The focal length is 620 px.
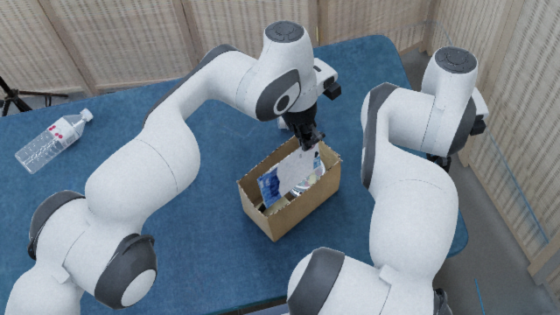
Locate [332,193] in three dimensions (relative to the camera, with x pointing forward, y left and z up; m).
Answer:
(1.604, -0.136, -0.093)

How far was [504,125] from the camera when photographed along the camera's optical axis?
204.5cm

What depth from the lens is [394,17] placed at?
2.431 meters

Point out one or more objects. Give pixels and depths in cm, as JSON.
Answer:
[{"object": "dark stand", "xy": [13, 94], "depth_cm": 222.0}, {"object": "clear plastic bottle", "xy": [49, 149], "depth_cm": 166.1}]

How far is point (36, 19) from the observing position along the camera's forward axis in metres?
2.279

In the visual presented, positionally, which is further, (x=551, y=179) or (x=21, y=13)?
(x=21, y=13)

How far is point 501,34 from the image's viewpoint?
6.061 ft

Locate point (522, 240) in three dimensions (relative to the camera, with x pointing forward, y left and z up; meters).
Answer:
(2.212, -0.862, -0.293)

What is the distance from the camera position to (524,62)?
1.795 meters

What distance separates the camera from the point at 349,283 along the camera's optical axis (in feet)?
2.464

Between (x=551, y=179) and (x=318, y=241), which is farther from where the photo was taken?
(x=551, y=179)

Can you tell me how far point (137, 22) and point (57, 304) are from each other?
5.282 feet

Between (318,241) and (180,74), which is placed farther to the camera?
(180,74)

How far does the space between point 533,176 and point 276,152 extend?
945mm

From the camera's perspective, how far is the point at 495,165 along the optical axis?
220.8 cm

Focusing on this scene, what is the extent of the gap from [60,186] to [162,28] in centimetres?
90.7

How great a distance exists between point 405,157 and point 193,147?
323 millimetres

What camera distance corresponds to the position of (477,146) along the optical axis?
2.293m
